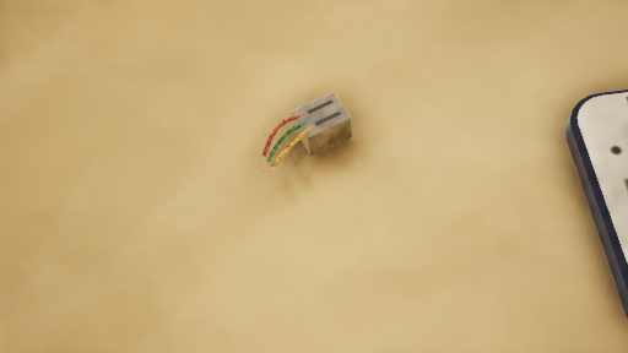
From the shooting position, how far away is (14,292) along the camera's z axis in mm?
194

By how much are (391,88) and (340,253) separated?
0.189 ft

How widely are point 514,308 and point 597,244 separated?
29 mm

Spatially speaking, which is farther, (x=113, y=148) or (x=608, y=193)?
(x=113, y=148)

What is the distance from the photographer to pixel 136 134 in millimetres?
218

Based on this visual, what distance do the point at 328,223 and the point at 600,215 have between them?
7.2 centimetres

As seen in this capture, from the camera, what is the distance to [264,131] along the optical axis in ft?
0.704

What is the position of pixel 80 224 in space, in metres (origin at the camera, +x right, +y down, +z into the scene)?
(-0.067, 0.014, 0.203)

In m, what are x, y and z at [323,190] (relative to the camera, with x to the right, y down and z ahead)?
(0.003, 0.004, 0.202)

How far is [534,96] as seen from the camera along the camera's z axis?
21.3cm

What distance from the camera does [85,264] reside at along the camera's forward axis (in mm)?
196

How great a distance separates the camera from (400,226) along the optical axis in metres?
0.194

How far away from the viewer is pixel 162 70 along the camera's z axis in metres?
0.231

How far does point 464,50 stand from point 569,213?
0.063 metres

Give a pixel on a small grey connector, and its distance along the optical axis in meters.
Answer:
[310, 120], 0.203 meters

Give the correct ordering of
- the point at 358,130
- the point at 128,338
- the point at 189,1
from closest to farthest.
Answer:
the point at 128,338
the point at 358,130
the point at 189,1

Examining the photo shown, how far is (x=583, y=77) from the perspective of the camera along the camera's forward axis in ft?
0.707
